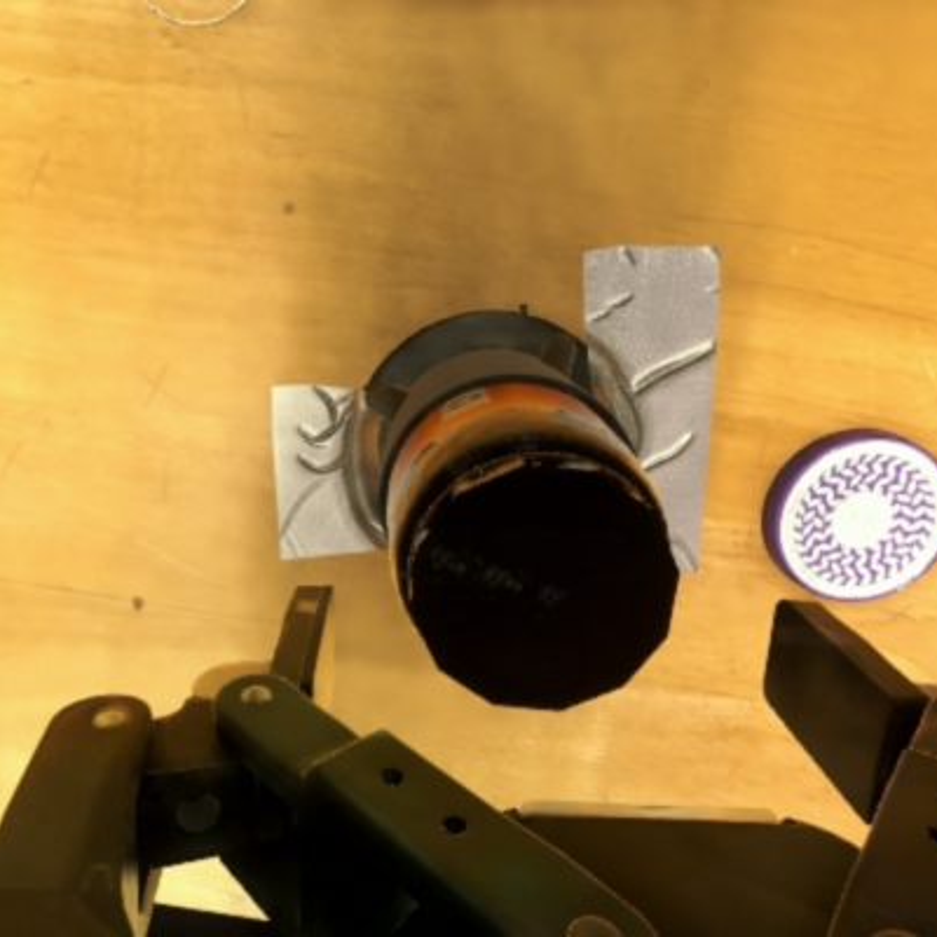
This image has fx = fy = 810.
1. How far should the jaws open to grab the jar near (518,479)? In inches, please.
Around 2.6 inches, I'd say.
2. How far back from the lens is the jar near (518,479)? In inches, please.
Approximately 7.1 inches.
